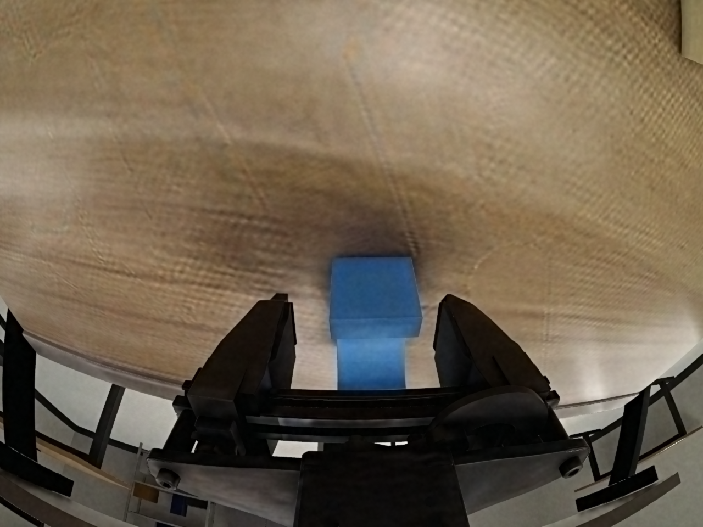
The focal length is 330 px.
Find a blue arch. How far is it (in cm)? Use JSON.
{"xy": [379, 284], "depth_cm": 11.2}
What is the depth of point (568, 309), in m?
0.149
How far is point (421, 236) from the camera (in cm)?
11.7
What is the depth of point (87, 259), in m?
0.123
